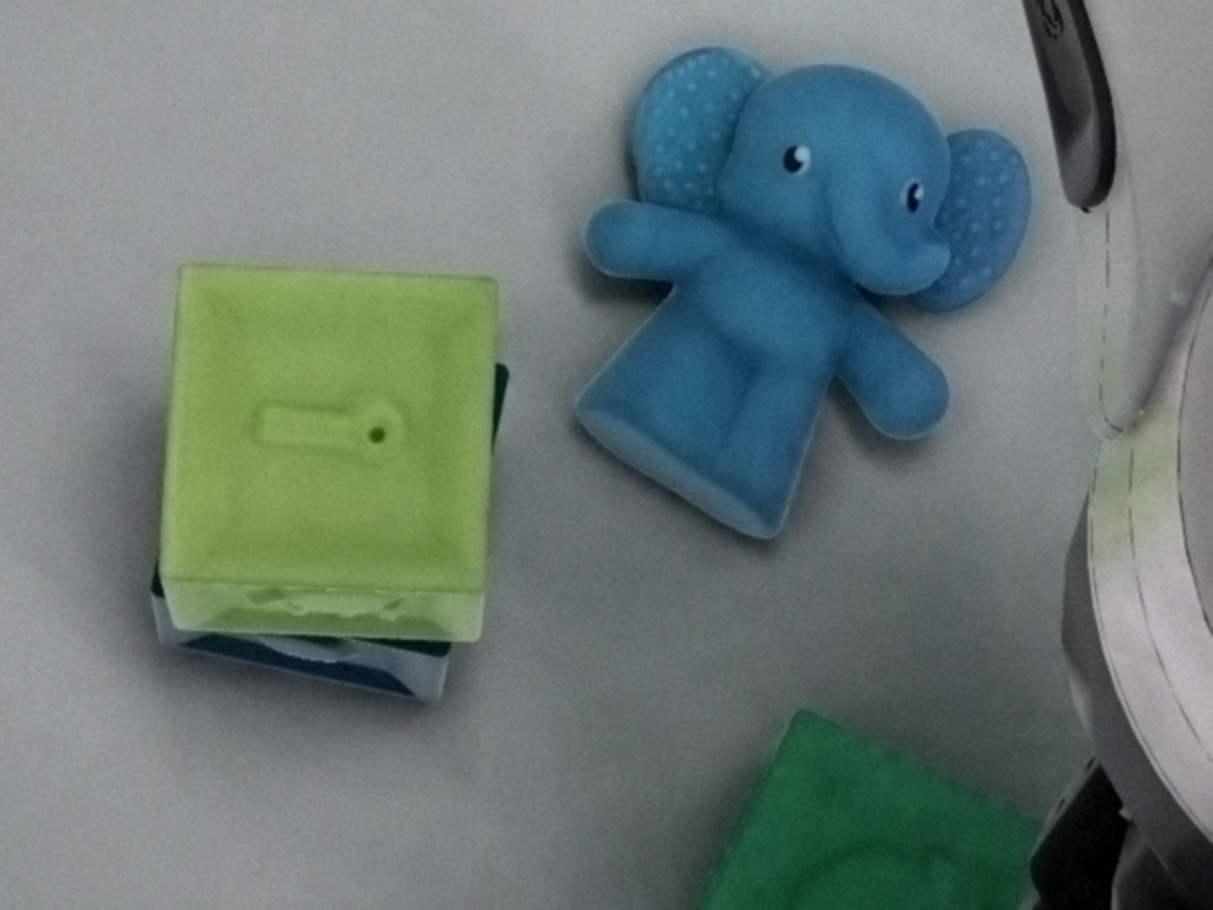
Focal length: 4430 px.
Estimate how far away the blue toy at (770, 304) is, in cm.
83.5
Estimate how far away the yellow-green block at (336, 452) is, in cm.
73.4
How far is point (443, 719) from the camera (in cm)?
82.9
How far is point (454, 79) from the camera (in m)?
0.86
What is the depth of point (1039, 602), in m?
0.84
